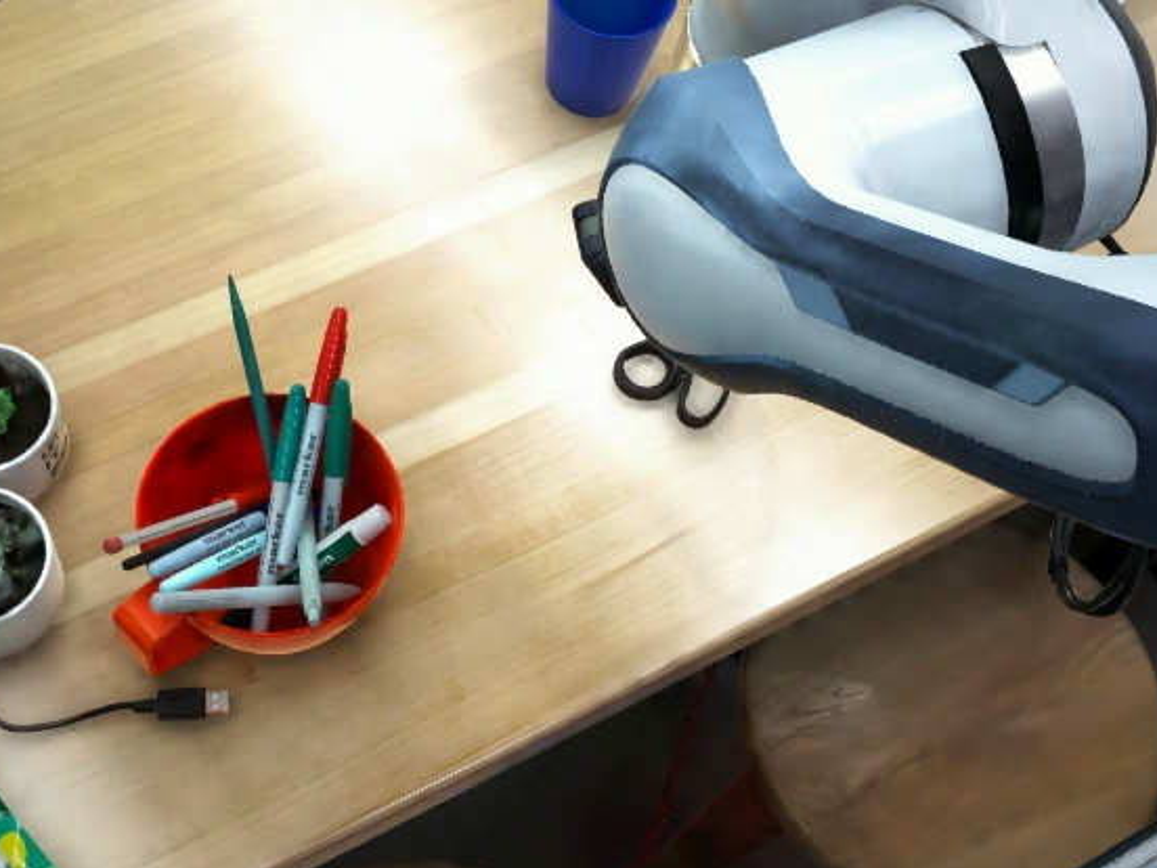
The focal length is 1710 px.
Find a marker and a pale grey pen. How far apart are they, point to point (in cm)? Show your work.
Marker: pixel (309, 441), depth ≈ 91.5 cm
Pale grey pen: pixel (269, 594), depth ≈ 89.8 cm
Difference across the image ≈ 8.2 cm
Depth difference = 91.5 - 89.8 = 1.7 cm
Distance = √(difference across the image² + depth difference²) = √(8.2² + 1.7²) = 8.4 cm
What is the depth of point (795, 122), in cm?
49.8
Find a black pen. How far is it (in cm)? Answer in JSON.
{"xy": [145, 556], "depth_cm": 87.0}
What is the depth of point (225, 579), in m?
0.963
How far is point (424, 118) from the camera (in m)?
1.113
